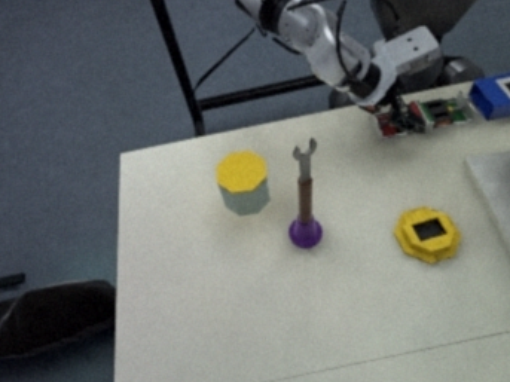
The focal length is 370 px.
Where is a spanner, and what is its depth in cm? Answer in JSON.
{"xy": [307, 193], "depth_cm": 41.8}
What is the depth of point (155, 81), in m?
2.040
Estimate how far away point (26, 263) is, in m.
1.503
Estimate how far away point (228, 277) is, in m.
0.496
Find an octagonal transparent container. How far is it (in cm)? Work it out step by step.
Location: (247, 176)
Opposite edges: (238, 151), (247, 215)
Apparent size = √((247 - 238)² + (215 - 151)²) = 65 px
Actual size ≈ 9.0 cm
Distance = focal length · actual size / apparent size = 370 · 9.0 / 65 = 51.2 cm
